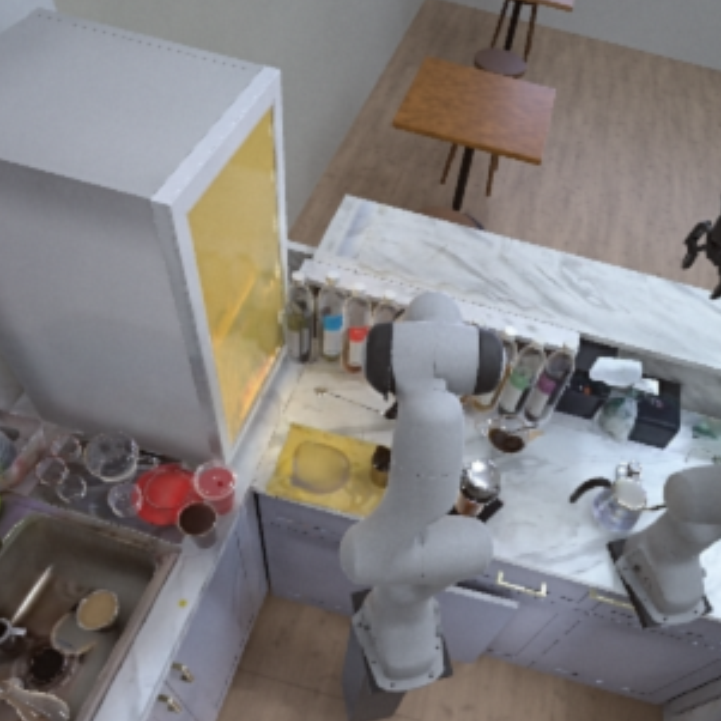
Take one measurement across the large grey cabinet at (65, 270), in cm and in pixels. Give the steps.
Real size ≈ 78.4 cm
Endpoints: (31, 402), (127, 31)
Apparent size = √((127 - 31)² + (402 - 31)²) = 383 px
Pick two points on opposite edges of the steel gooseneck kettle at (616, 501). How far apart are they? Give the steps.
Real size ≈ 13.4 cm
Endpoints: (600, 524), (633, 479)
Apparent size = √((633 - 600)² + (524 - 479)²) = 56 px
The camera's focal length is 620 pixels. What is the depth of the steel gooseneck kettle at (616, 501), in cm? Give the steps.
Depth = focal length × real size / apparent size = 620 × 13.4 / 56 = 148.4 cm
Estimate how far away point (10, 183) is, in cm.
90.4
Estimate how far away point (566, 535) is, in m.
1.491
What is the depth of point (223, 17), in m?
1.982
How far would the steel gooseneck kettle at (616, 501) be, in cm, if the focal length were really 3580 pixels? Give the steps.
Depth = focal length × real size / apparent size = 3580 × 13.4 / 56 = 856.6 cm
